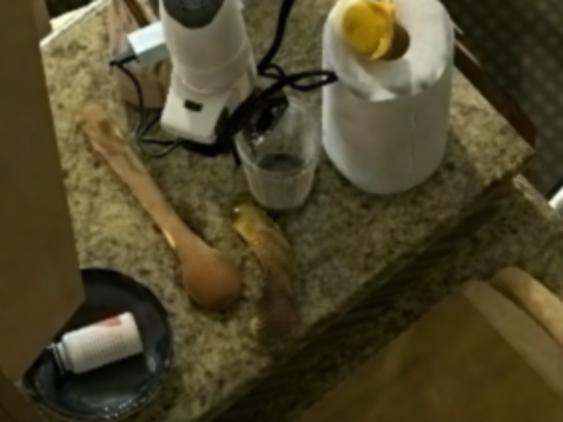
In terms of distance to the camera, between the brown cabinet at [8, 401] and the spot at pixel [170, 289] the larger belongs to the spot at pixel [170, 289].
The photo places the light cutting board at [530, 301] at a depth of 4.54 m.
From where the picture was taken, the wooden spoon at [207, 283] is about 4.44 m away.
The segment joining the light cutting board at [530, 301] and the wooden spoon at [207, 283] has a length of 0.40 m.
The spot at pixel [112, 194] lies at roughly 4.49 m from the camera.
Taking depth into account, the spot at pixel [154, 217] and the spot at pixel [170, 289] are 0.09 m apart.
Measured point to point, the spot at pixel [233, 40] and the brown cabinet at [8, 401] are 1.32 m apart.
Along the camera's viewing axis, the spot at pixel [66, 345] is 4.37 m out.
